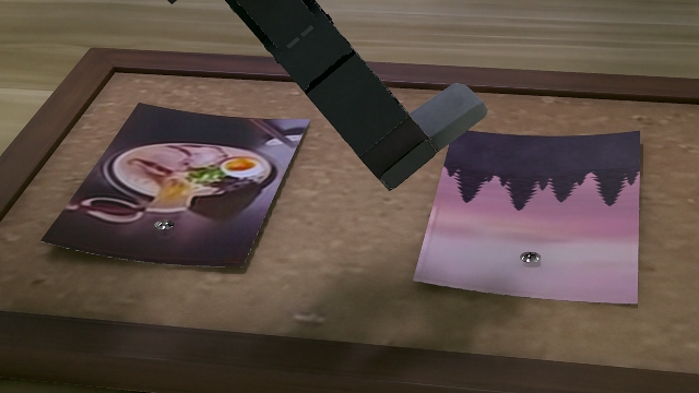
### how far away is the spot at (549,49) from the camera in this shot
Report lengths in centimeters.
86.3 cm

### How far from the camera would you say the spot at (627,20) is? Report lengths in centimeters.
89.6 cm

### Between the spot at (634,45) and the spot at (507,169), which is nearer the lens?
The spot at (507,169)

